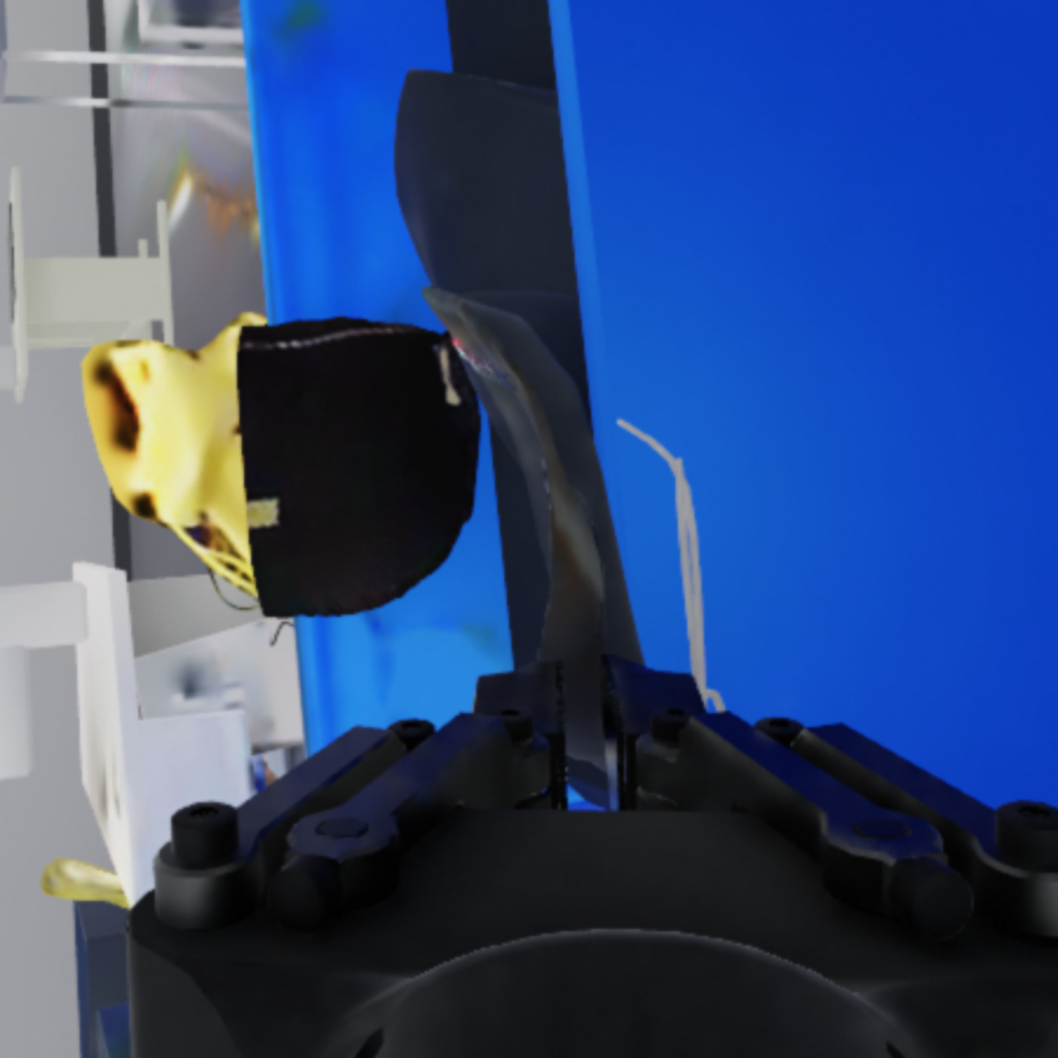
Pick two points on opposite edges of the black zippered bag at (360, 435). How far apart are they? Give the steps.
Real size ≈ 17.1 cm
Edges: (352, 316), (373, 609)
Apparent size = √((373 - 352)² + (609 - 316)²) = 294 px
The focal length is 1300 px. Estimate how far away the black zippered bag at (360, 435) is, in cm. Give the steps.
Distance = focal length × real size / apparent size = 1300 × 17.1 / 294 = 75.6 cm
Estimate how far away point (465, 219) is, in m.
0.62
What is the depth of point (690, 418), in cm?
39.1
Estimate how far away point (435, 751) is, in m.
0.15
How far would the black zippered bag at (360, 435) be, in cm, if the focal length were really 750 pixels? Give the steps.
Distance = focal length × real size / apparent size = 750 × 17.1 / 294 = 43.6 cm
